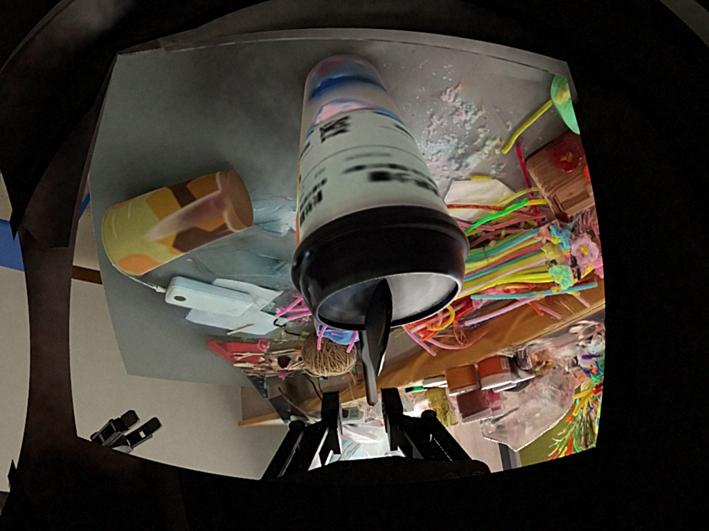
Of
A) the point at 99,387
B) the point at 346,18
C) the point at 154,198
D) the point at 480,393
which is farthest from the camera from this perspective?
the point at 99,387

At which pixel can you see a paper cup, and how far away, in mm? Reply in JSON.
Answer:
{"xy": [174, 225], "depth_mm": 270}

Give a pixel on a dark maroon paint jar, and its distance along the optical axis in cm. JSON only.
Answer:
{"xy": [476, 399], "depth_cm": 57.2}

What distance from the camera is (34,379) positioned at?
0.009 m

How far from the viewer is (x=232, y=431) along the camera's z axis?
1.729 m

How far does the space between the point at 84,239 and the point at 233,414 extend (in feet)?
4.426

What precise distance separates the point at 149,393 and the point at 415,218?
6.608 ft

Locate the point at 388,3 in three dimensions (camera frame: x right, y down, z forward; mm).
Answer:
(2, -14, 14)

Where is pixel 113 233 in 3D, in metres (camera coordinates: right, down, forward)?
(-0.235, -0.032, 0.264)

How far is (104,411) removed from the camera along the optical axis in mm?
1342

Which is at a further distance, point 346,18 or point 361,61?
point 361,61

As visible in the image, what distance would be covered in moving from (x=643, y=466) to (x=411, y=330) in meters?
0.508

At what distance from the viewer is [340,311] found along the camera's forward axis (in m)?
0.161

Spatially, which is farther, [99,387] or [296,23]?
[99,387]

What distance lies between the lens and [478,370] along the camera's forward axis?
0.592 m

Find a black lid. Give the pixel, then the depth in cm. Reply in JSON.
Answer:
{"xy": [347, 256], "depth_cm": 12.6}

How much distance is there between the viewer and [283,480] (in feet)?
0.341

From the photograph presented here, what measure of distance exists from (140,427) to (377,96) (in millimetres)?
489

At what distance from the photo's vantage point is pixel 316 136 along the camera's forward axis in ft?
0.553

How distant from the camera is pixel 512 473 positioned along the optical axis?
16mm
